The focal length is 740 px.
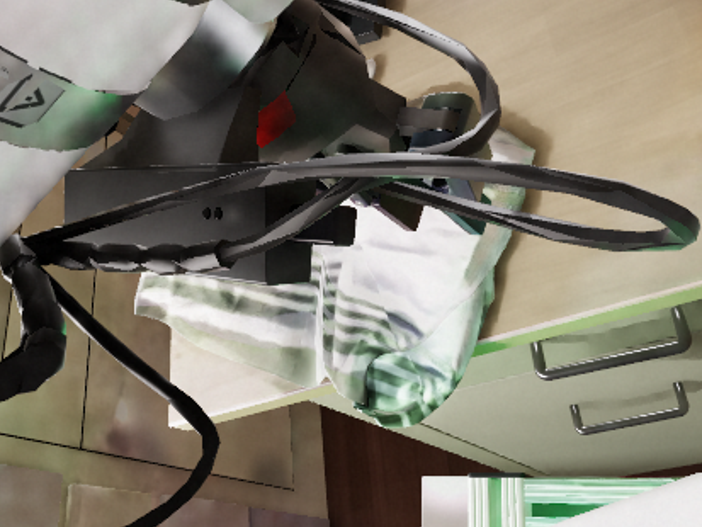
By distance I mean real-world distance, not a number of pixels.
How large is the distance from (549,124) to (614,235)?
36.8 cm

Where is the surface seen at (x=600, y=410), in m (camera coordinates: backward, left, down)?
(-0.801, -0.263, 0.155)

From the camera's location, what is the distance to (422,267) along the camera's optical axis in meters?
0.520

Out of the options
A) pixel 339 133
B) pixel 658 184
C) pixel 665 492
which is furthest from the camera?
pixel 658 184

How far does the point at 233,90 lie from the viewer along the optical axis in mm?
266

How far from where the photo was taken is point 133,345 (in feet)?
3.909

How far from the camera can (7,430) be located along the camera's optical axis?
950 millimetres

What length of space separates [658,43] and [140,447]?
3.079ft

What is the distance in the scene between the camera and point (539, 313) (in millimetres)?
472

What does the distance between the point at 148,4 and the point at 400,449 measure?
1430mm

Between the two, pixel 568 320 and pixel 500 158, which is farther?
pixel 500 158

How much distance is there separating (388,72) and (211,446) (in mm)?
453

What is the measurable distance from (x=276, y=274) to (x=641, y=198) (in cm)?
12.0

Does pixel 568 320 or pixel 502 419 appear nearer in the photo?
pixel 568 320

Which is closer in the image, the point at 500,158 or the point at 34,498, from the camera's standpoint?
the point at 500,158

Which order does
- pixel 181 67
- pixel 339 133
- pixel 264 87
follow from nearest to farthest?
pixel 181 67 < pixel 264 87 < pixel 339 133

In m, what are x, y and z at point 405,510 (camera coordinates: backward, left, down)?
(-1.456, -0.104, 0.476)

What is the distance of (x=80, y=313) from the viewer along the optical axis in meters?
0.228

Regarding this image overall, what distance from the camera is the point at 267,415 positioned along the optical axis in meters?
1.455

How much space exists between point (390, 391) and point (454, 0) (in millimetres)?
319

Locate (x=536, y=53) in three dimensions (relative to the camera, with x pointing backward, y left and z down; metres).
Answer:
(-0.541, -0.134, -0.153)

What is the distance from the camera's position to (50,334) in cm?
19.5

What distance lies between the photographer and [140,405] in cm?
116.7
